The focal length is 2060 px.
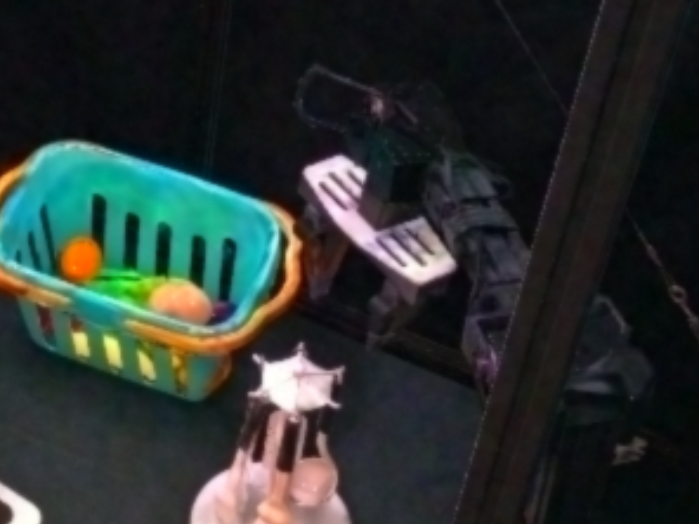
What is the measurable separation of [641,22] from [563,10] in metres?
1.106

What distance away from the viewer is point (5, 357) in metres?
1.861

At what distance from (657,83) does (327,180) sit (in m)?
1.117

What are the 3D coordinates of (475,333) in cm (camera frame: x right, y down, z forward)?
(8.1, 4.6, 132.6)

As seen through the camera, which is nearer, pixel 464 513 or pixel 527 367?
pixel 527 367

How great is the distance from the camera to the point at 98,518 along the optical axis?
1.749m

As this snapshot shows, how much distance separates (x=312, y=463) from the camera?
5.752 ft

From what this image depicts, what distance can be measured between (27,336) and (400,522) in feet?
1.268

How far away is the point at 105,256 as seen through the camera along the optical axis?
1934 millimetres

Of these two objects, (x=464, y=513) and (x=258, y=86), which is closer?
(x=464, y=513)

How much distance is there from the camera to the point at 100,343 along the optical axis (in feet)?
5.965

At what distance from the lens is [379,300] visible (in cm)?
162.7

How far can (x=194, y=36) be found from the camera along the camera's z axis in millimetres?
1814

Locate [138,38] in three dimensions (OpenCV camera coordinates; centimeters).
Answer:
(-18.8, -19.8, 184.3)

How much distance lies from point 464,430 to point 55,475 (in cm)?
37.4

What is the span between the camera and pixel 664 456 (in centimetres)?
186.6
